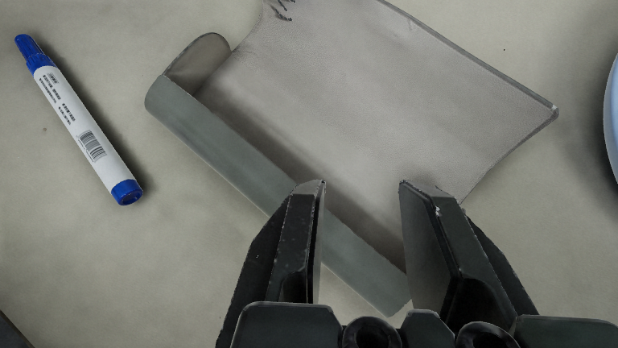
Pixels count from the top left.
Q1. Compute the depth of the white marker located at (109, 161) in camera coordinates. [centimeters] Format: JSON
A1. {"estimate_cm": 17.1}

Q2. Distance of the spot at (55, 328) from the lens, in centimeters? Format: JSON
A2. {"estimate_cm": 16.4}

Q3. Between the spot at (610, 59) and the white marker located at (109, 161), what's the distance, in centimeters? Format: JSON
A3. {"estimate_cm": 27.5}

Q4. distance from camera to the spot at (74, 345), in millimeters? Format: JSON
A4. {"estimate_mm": 161}

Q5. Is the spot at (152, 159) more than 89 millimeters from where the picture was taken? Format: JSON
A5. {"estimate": true}

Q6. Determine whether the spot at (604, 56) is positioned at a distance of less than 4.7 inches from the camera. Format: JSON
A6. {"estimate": false}

